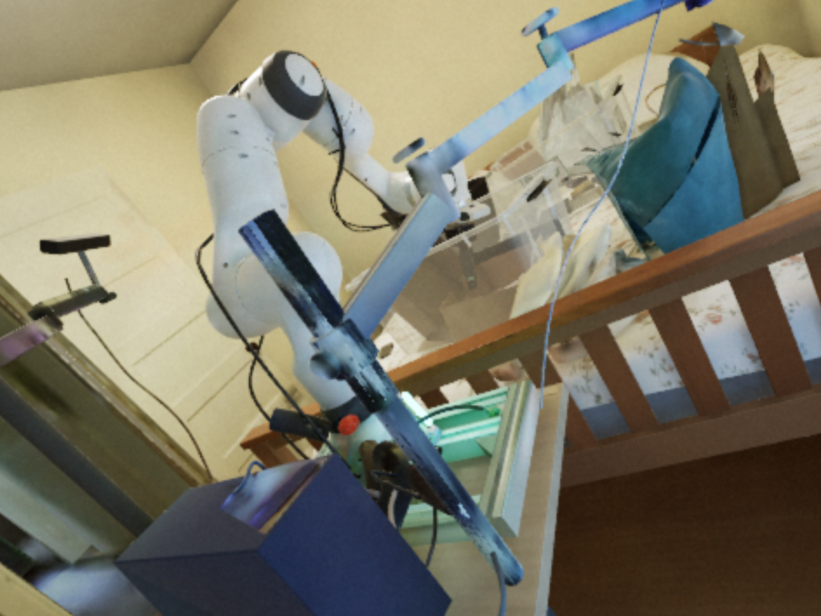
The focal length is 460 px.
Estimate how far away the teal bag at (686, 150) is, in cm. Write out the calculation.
Physical size ≈ 35.9 cm
Endpoints: (614, 206), (773, 84)
Size in the image = √((773 - 614)² + (206 - 84)²) = 200 px
Distance from the camera = focal length × physical size / size in the image = 460 × 35.9 / 200 = 82.6 cm
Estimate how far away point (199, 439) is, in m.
2.25
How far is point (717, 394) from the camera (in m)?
0.78
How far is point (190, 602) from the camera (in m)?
0.53
